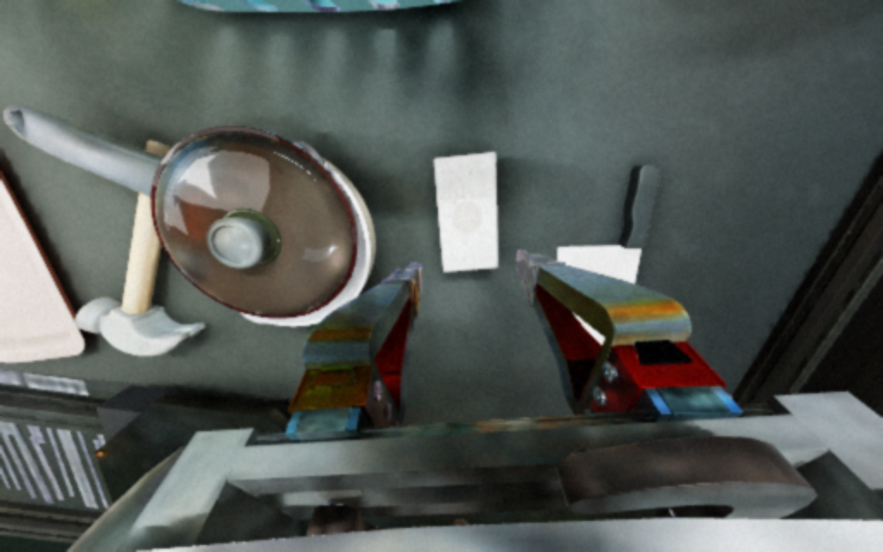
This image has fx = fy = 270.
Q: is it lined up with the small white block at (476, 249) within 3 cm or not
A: Yes.
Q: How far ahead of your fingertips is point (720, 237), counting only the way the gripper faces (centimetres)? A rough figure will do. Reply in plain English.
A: Along the tool axis, point (720, 237) sits beyond the tool tip by 4 cm.
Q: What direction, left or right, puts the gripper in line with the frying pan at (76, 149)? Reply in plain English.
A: The frying pan at (76, 149) is positioned to the gripper's left.
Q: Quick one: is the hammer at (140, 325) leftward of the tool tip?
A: Yes.
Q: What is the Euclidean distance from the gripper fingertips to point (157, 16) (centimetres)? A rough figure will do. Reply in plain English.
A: Distance from the fingertips to point (157, 16): 23 cm.
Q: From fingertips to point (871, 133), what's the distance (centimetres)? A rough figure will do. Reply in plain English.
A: Straight-line range from the fingertips to point (871, 133): 27 cm.
